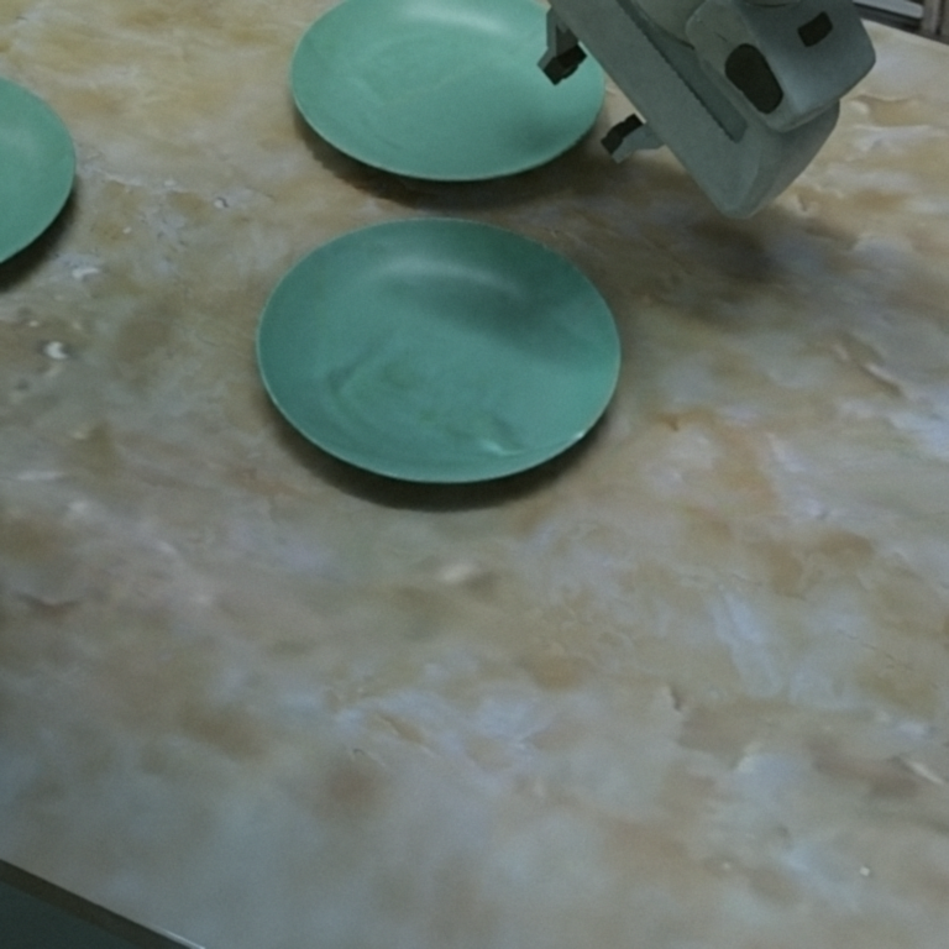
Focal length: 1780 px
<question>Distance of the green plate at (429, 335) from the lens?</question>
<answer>Close to 88.9 cm.</answer>
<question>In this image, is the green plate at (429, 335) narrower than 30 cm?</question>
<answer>yes</answer>
